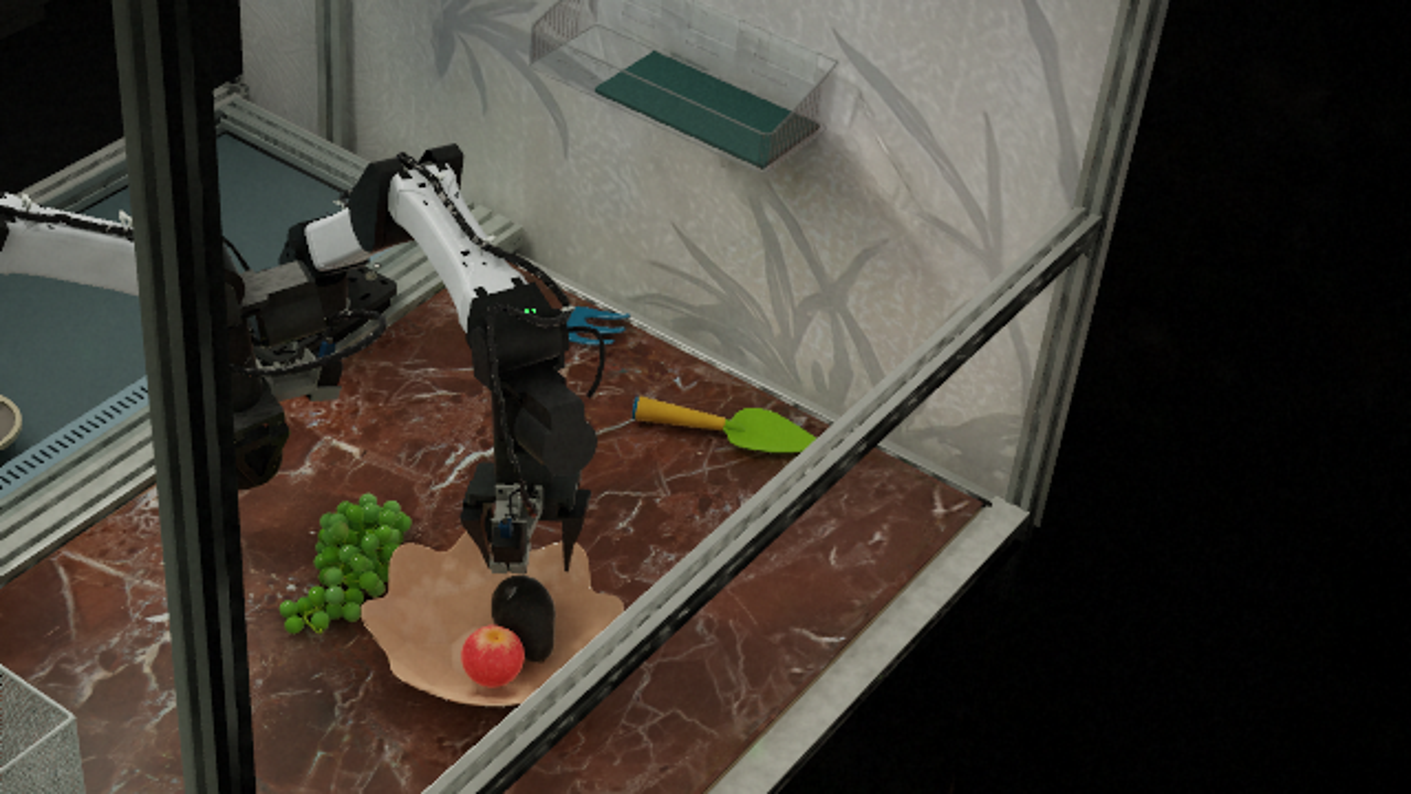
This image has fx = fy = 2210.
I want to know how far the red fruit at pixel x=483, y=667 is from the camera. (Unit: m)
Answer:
Around 2.11 m
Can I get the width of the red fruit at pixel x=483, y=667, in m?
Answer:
Around 0.06 m
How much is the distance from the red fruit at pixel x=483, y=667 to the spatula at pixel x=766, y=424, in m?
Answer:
Around 0.53 m
